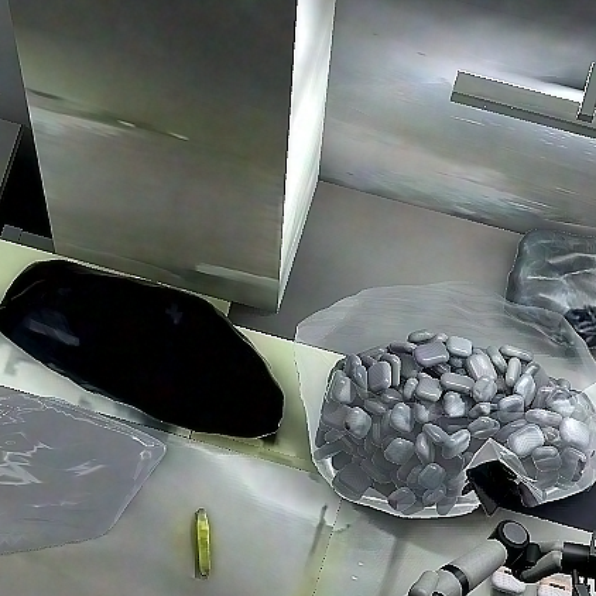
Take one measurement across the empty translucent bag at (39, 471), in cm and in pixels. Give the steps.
True size: about 29.4 cm
Edge pixels: (6, 552), (69, 402)
Size in the image = sqrt((69 - 6)^2 + (552 - 402)^2) = 163 px
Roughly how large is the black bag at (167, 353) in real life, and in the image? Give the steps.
True size: about 55.7 cm
Edge pixels: (10, 288), (283, 402)
Size in the image = sqrt((283 - 10)^2 + (402 - 288)^2) = 296 px
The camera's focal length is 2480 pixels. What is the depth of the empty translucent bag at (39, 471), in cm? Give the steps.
Distance from the camera = focal length * true size / size in the image = 2480 * 29.4 / 163 = 447.3 cm
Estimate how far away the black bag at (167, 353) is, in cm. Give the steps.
Distance from the camera = focal length * true size / size in the image = 2480 * 55.7 / 296 = 466.7 cm
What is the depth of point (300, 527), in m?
4.48
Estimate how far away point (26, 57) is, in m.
3.79
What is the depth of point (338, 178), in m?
4.61
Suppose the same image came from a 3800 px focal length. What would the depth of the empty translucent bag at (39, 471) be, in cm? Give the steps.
Distance from the camera = focal length * true size / size in the image = 3800 * 29.4 / 163 = 685.4 cm
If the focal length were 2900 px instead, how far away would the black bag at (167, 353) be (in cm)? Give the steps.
Distance from the camera = focal length * true size / size in the image = 2900 * 55.7 / 296 = 545.7 cm
